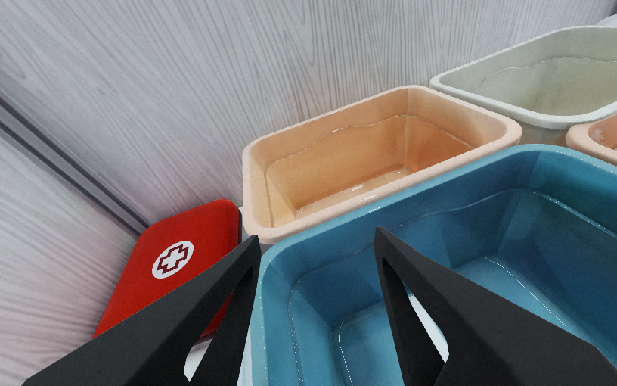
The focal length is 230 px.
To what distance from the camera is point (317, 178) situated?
1.464 ft

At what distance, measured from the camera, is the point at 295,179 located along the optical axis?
0.438 meters

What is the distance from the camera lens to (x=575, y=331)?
222mm

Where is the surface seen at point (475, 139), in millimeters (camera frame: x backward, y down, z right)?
(-281, -72, 226)

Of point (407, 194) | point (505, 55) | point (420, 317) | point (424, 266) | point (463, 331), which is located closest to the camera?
point (463, 331)

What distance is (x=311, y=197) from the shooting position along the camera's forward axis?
0.471 metres

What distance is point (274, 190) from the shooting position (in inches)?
15.63

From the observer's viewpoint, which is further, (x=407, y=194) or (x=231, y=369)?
(x=407, y=194)

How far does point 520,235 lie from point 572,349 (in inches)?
11.94

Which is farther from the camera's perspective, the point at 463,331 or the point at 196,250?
the point at 196,250

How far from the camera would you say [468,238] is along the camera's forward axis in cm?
26.8

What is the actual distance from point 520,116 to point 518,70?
264mm

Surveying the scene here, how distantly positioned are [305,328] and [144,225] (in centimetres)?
44.6

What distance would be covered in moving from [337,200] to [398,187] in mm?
251

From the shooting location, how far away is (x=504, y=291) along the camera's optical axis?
10.46 inches

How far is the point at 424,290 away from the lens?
0.063 metres

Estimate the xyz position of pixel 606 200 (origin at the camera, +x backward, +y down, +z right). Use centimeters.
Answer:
(-17.3, 0.6, 25.4)

